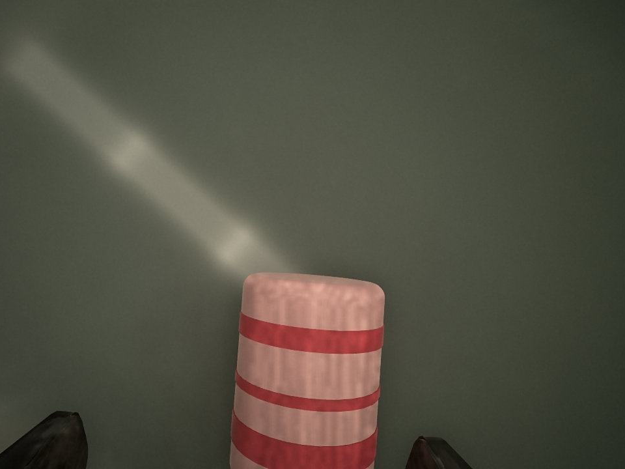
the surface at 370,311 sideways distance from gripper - 25 mm right
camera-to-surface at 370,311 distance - 82 mm
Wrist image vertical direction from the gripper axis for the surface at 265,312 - up
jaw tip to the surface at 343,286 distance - 44 mm
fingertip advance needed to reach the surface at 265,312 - 5 mm
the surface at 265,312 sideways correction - 4 mm right
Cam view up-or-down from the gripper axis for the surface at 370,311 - up
